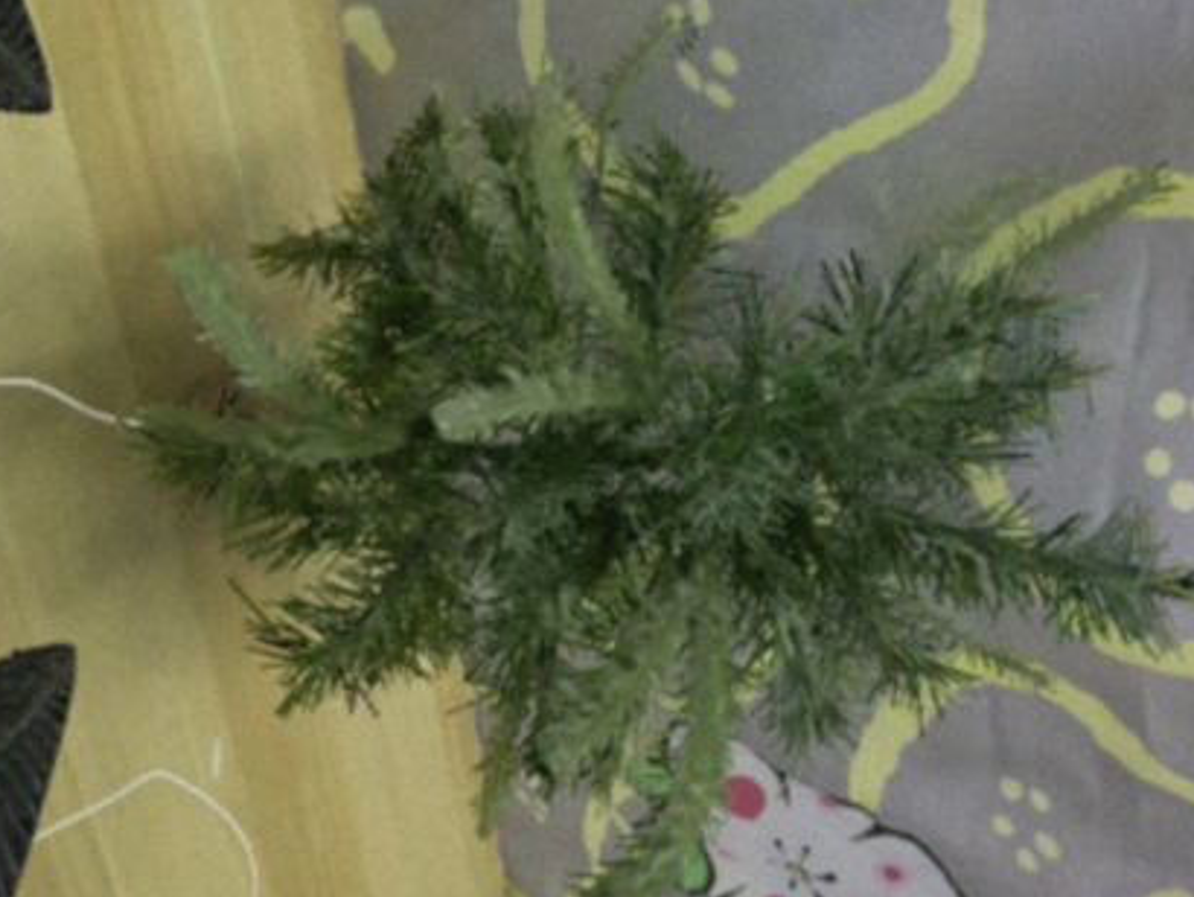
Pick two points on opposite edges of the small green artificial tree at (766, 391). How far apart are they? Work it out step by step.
Actual span ≈ 30.3 cm
Edge pixels: (266, 655), (1158, 186)
Span in pixels = √((1158 − 266)² + (655 − 186)²) = 1008 px
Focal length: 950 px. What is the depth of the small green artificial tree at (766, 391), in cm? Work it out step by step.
Depth = focal length × actual span / span in pixels = 950 × 30.3 / 1008 = 28.6 cm
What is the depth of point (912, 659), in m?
0.289
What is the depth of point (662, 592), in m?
0.268
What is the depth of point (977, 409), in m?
0.299
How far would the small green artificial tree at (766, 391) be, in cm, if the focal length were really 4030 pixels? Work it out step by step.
Depth = focal length × actual span / span in pixels = 4030 × 30.3 / 1008 = 121.1 cm
